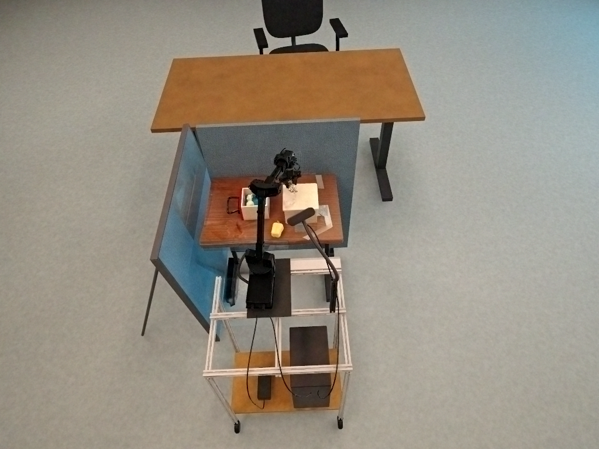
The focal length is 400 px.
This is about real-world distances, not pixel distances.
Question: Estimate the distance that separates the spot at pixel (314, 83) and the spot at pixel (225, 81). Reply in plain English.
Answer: Around 0.55 m.

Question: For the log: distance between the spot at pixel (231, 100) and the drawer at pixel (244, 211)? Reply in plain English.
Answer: I get 0.91 m.

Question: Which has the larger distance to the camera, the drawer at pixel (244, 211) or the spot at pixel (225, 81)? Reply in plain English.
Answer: The spot at pixel (225, 81) is more distant.

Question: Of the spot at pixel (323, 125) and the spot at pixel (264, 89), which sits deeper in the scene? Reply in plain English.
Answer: The more distant is the spot at pixel (264, 89).

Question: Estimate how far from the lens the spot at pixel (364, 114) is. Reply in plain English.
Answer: I'd say 2.21 m.

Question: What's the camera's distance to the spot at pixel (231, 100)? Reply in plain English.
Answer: It's roughly 2.33 m from the lens.

